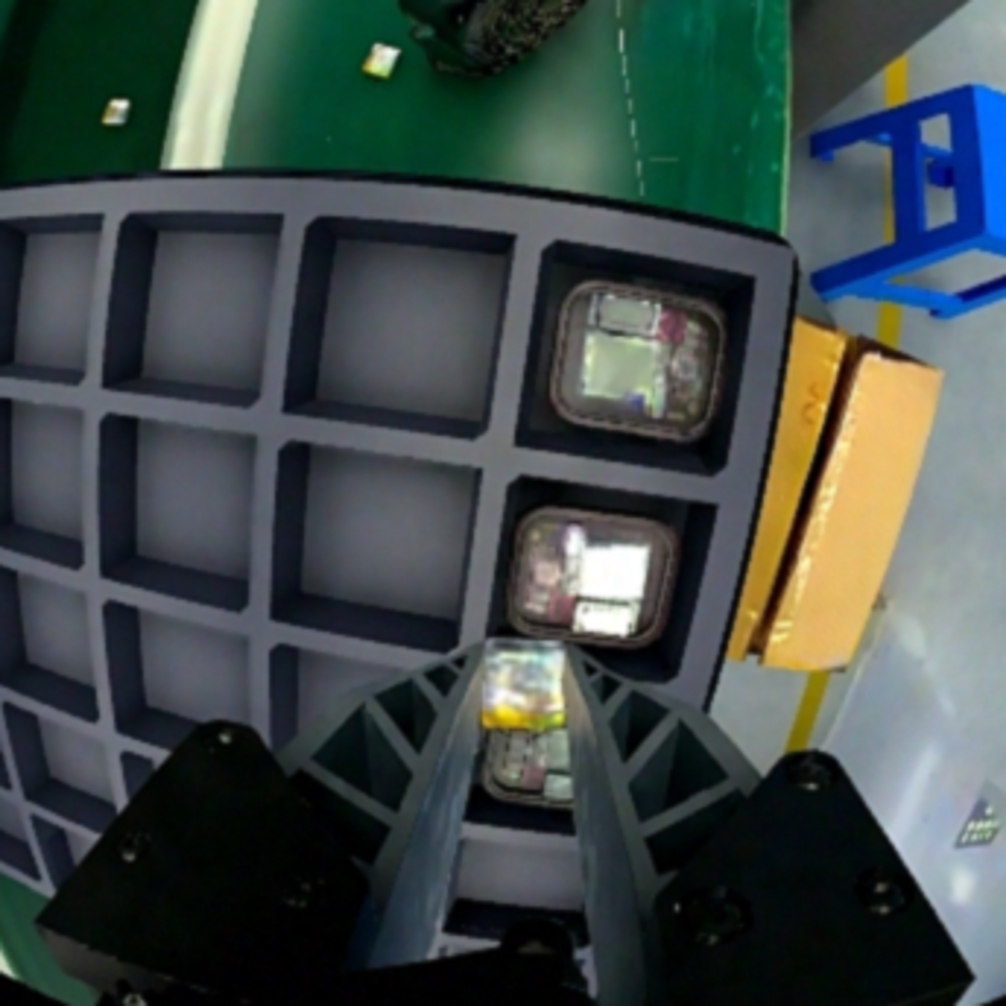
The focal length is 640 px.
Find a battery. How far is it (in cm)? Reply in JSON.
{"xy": [539, 665], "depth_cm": 11.7}
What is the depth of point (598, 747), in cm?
7.2
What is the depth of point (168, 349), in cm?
16.4
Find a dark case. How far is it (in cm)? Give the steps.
Location: (562, 592)
Endpoints: (508, 564), (674, 586)
Size in pixels = √((674 - 508)² + (586 - 564)²) = 167 px
Physical size ≈ 4.3 cm
Distance = focal length × physical size / size in pixels = 640 × 4.3 / 167 = 16.5 cm
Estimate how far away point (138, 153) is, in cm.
33.9
